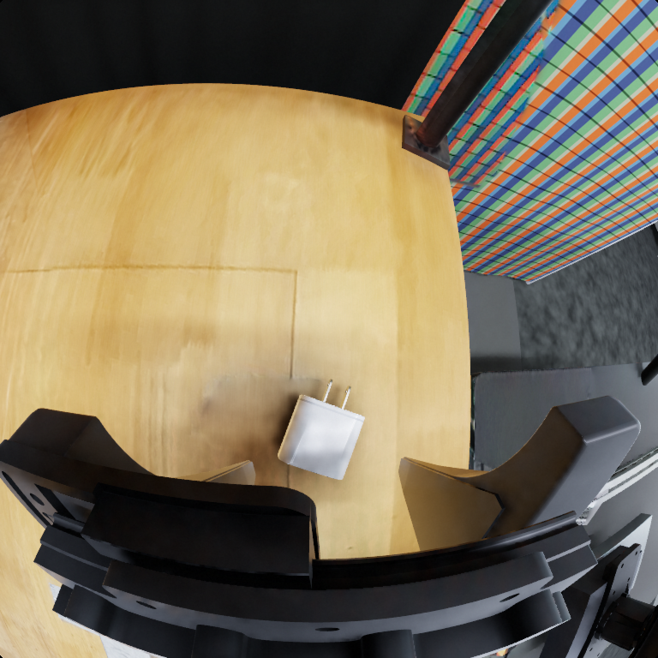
1. which is nearer, the white charger located at (306, 444) or point (598, 354)
Format: JSON
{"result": "white charger located at (306, 444)"}
2. depth of point (19, 276)
Give it in m. Format: JSON
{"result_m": 0.179}
3. Report the depth value at point (299, 417). Give it in m. Format: JSON
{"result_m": 0.183}
4. How far is point (38, 237) from where the picture was taken? Give it in m. Format: JSON
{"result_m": 0.188}
5. Of point (337, 277) and point (200, 468), which one is farther from the camera? Format: JSON
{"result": "point (337, 277)"}
6. How far from the camera would you say point (438, 473) is? Give it in m. Format: JSON
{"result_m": 0.098}
